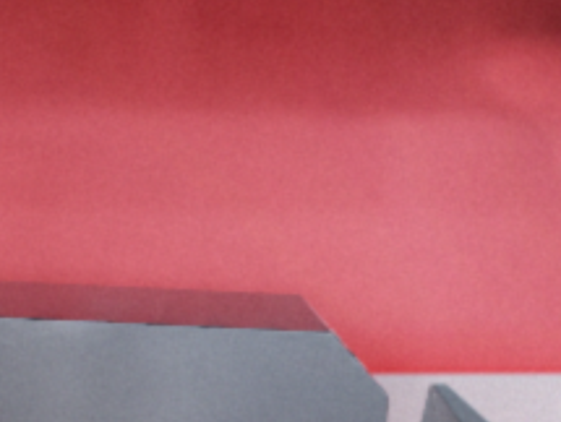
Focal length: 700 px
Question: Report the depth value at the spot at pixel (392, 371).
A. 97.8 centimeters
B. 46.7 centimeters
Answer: A

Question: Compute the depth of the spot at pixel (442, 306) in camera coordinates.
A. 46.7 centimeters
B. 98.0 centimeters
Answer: B

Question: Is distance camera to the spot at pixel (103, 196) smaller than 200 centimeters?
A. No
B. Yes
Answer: B

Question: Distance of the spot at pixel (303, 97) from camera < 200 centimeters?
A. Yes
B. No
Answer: A

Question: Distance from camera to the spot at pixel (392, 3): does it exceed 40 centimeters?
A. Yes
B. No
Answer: A

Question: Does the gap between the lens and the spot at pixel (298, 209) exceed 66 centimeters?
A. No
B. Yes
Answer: B

